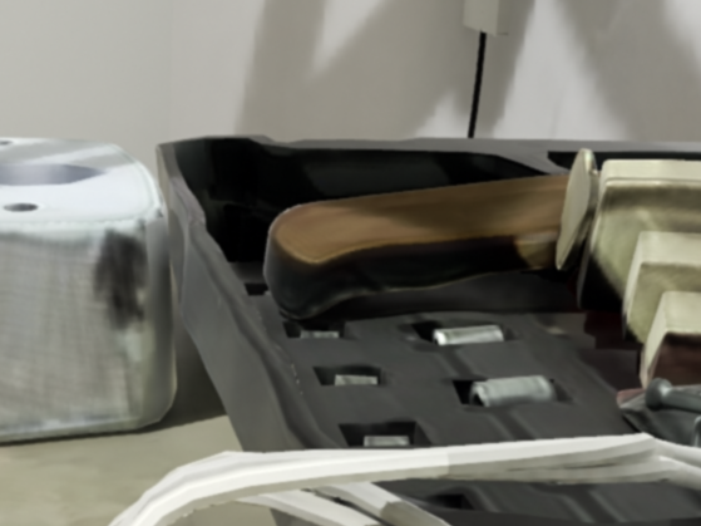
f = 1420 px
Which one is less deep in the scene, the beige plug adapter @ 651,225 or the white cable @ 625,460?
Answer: the white cable
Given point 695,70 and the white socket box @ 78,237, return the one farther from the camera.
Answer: Point 695,70, I'd say.
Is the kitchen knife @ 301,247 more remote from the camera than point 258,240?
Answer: No
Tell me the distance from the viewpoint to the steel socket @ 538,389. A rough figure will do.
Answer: 29 cm.
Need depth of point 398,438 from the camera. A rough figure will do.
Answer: 26 cm or so.
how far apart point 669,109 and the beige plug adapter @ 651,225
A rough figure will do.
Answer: Estimated: 59 cm.
